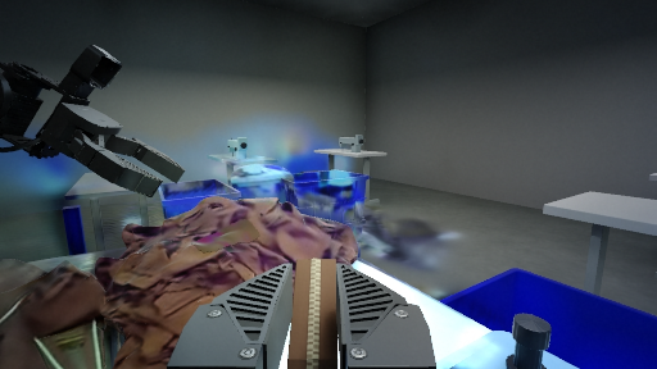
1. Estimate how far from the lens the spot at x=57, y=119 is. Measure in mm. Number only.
402
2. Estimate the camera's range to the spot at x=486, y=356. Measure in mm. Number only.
172
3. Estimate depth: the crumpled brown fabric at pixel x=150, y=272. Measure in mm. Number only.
567
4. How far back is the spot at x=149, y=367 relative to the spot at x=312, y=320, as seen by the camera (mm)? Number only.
282
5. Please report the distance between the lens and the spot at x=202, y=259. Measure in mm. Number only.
572
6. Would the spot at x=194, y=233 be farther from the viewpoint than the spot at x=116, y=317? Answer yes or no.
yes
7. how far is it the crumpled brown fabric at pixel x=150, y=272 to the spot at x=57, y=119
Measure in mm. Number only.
294
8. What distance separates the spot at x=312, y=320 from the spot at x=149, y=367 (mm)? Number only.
416
